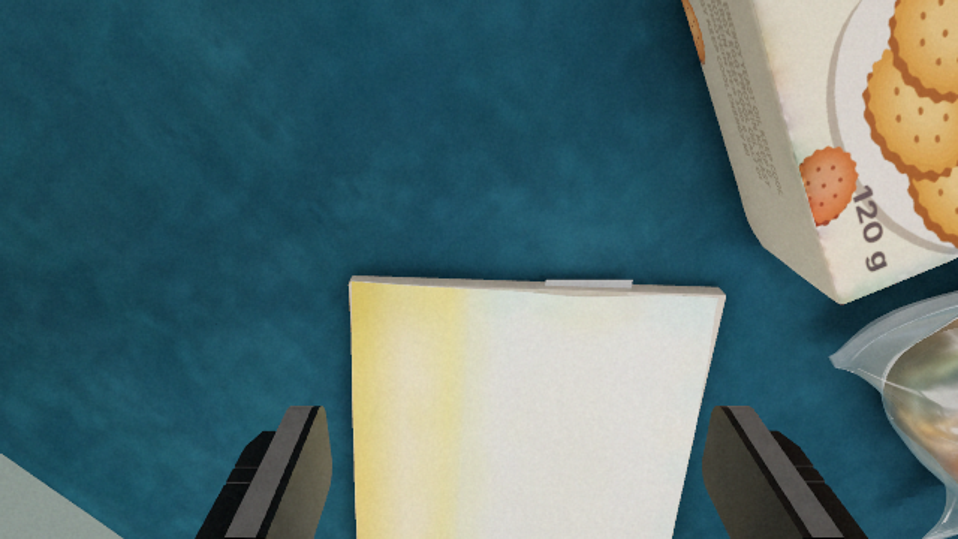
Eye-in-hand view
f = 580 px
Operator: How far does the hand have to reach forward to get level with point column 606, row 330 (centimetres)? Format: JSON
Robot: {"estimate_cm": 9.1}
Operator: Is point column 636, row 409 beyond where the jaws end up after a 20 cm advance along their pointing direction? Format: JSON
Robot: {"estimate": false}
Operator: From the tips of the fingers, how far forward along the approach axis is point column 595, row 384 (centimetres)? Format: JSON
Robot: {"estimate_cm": 9.1}
